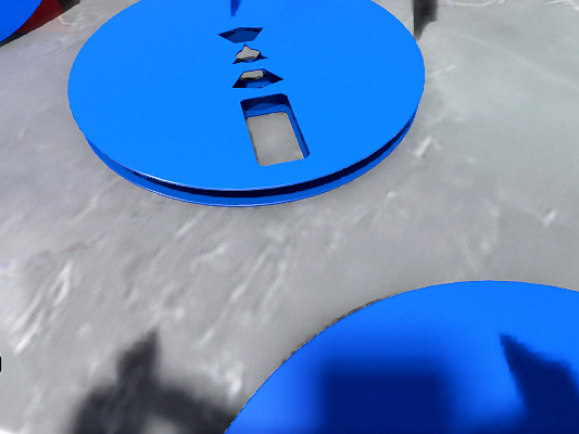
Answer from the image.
**Question:** Looking at this photo, what's the depth of the spot at pixel (45, 381)?
**Answer:** 12.4 centimeters

**Question:** What depth does the camera see the spot at pixel (7, 235) at?
**Answer:** 15.6 centimeters

**Question:** the spot at pixel (426, 417) further from lens than the spot at pixel (262, 265)
**Answer:** No

